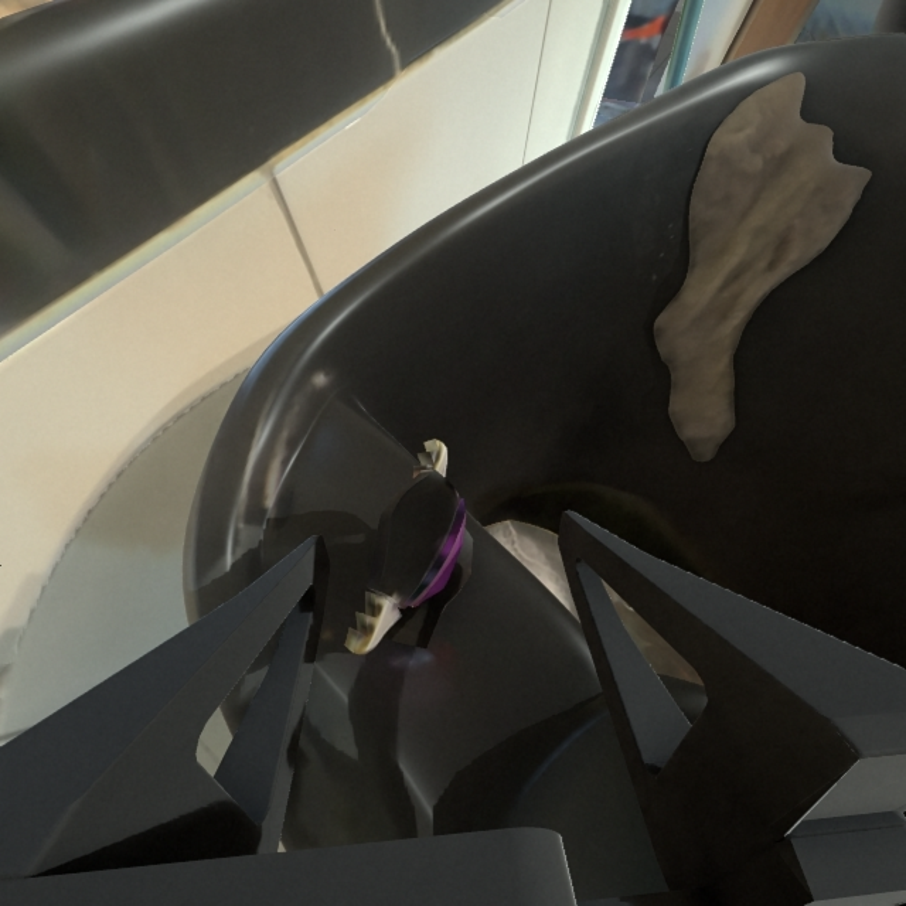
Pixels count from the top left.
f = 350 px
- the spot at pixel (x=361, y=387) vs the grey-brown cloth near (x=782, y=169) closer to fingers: The spot at pixel (x=361, y=387)
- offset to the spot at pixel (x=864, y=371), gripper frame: 32.0 centimeters right, 0.0 centimeters up, 15.1 centimeters forward
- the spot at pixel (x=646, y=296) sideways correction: 18.5 centimeters right
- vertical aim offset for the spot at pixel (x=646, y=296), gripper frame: 4.3 centimeters up
